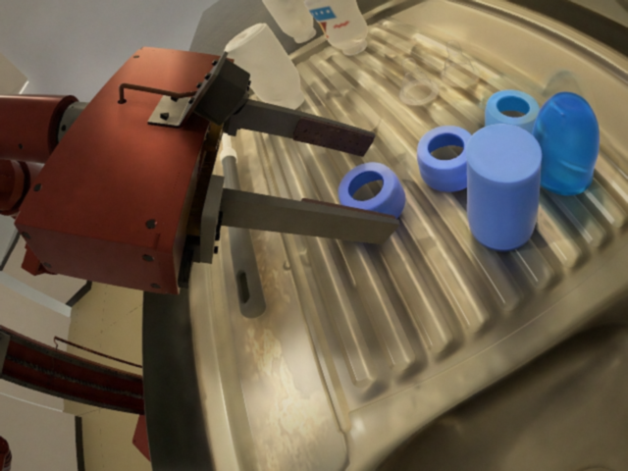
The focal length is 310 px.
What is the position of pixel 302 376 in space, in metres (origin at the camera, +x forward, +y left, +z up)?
(0.178, 0.007, -0.087)

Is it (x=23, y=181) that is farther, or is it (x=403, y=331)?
(x=23, y=181)

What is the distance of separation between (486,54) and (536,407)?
352mm

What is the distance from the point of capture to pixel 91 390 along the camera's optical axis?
2.361ft

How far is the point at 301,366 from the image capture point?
181 mm

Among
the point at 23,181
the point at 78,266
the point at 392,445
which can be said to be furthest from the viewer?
the point at 23,181

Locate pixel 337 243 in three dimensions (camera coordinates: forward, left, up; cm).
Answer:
(21.5, -1.6, -0.6)

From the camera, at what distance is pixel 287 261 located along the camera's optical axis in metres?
0.227

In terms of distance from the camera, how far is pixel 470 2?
0.965 ft

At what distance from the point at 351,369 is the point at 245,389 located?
78mm

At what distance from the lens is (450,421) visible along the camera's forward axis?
0.772 feet

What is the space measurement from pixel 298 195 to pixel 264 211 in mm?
111

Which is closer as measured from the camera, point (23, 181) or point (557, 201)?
point (557, 201)

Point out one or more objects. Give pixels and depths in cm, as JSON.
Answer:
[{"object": "tall blue cap", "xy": [501, 180], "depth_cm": 11.1}, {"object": "blue translucent dome cap", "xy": [561, 129], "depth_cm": 12.0}, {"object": "white printed bottle", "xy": [346, 15], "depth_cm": 28.5}, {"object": "bottle brush", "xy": [245, 258], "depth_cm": 22.4}, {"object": "blue ring collar", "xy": [394, 194], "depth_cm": 18.7}, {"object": "clear nipple", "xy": [422, 91], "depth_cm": 23.5}]

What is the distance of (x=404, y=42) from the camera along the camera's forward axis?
0.305 metres

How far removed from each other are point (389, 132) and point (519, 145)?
0.138m

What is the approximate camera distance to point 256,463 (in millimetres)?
158

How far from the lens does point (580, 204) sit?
0.139 meters
